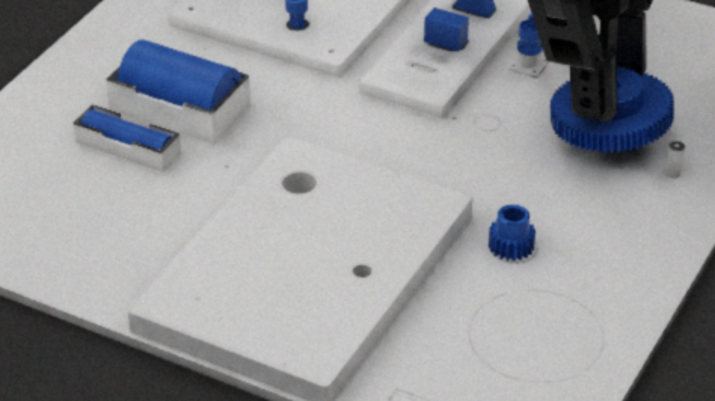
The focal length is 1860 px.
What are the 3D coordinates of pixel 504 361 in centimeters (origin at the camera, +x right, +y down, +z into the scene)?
(6.7, 7.3, 84.4)

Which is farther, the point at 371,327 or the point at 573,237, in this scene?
the point at 573,237

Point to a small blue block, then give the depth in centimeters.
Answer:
(477, 3), 104.0 centimeters

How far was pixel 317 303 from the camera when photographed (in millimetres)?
853

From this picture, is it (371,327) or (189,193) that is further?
(189,193)

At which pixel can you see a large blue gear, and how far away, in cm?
[641, 94], 94.1 cm

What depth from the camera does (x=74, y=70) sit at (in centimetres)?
102.0

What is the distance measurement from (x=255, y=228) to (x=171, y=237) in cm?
4.6

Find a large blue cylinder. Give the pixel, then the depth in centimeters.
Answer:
(165,70), 96.7 centimeters

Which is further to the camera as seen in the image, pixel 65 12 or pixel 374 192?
pixel 65 12

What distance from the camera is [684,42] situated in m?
1.038

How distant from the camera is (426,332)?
0.858 meters

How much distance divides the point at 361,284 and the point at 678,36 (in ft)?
0.928

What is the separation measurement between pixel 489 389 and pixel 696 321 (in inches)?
4.39

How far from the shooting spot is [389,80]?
99.7 cm

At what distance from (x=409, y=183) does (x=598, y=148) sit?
0.318 feet

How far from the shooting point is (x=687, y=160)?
957 mm

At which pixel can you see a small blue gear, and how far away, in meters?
(513, 243), 0.891 meters

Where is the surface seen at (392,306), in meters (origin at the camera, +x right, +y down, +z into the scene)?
(0.016, 0.049, 0.856)

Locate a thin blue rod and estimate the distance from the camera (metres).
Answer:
[135, 133], 0.952 metres

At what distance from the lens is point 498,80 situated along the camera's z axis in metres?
1.011

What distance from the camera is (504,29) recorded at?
103.4 cm
